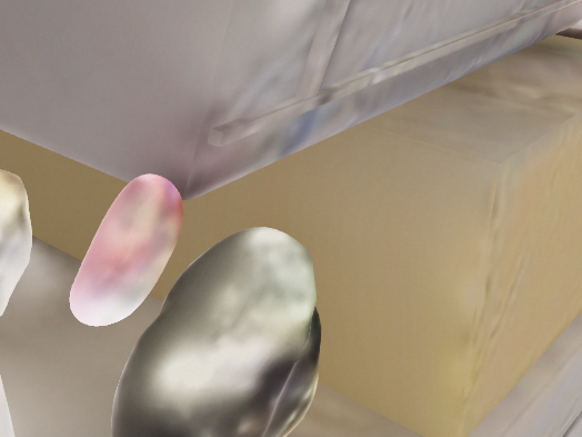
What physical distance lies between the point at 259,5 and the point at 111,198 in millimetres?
229

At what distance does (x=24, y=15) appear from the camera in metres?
0.243

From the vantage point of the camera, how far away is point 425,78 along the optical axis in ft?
1.016

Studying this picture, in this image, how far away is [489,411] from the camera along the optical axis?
34.3cm

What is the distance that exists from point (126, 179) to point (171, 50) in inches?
1.91

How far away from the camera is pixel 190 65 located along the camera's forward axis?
207 mm

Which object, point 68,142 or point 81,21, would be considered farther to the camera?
point 68,142

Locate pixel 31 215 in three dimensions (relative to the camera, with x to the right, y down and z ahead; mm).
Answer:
(-143, -2, 461)

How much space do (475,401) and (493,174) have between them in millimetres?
100

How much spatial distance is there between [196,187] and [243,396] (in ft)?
0.291

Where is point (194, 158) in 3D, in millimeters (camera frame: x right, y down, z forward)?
(-25, -16, 222)

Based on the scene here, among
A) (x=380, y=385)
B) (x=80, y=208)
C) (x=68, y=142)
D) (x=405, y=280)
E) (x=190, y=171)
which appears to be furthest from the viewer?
(x=80, y=208)

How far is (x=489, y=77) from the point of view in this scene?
0.355 meters

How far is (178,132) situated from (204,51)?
0.025 meters

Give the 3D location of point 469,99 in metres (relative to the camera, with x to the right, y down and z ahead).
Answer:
(0.069, -0.046, 0.327)

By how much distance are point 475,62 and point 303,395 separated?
150 millimetres

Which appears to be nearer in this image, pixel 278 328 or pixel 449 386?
pixel 278 328

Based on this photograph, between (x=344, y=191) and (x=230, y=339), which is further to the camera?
(x=344, y=191)

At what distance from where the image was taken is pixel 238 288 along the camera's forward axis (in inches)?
11.85

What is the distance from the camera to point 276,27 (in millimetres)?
210

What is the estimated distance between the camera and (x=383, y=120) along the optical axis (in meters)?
0.303

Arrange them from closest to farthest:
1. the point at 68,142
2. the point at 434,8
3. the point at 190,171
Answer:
the point at 190,171 < the point at 68,142 < the point at 434,8

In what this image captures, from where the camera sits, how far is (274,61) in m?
0.220
